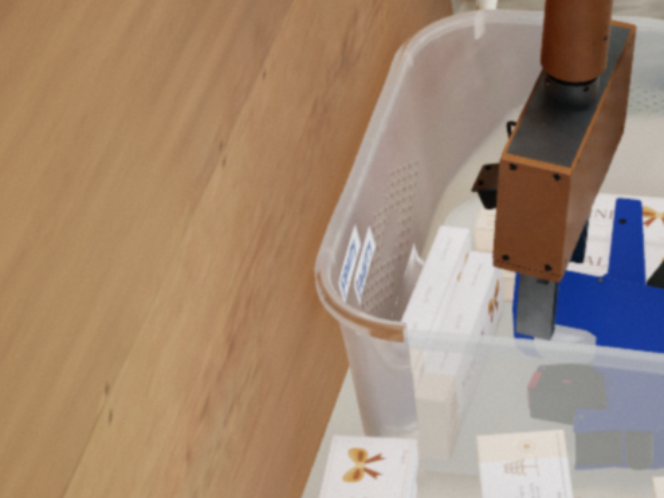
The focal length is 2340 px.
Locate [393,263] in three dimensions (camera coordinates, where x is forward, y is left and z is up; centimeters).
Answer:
(159.0, -4.2, -1.0)

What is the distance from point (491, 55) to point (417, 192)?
11.2cm

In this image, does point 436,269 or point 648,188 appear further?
point 648,188

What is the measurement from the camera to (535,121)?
1.416 meters

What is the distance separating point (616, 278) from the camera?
5.142 ft

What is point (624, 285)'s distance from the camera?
5.097 feet

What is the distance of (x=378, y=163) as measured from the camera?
1.553 metres

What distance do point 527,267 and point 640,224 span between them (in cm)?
19.0

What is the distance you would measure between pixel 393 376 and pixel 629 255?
23.1 cm

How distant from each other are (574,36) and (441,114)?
11.73 inches

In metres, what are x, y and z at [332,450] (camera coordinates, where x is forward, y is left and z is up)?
(1.436, 0.000, -0.123)

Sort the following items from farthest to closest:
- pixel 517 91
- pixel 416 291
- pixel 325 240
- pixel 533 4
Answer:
1. pixel 533 4
2. pixel 517 91
3. pixel 416 291
4. pixel 325 240

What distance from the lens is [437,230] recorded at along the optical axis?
5.549 feet

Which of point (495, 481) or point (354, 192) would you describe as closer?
point (495, 481)

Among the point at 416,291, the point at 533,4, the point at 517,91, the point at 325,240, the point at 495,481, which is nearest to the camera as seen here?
the point at 495,481

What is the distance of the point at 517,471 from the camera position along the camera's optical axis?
1.377m

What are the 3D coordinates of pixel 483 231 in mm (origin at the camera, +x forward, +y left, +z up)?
(1659, -107, 12)

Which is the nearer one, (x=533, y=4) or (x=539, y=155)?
(x=539, y=155)

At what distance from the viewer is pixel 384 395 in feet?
4.763

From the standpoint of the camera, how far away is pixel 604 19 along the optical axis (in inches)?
54.60

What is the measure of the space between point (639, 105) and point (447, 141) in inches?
5.49

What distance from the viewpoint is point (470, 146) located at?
1.706 m
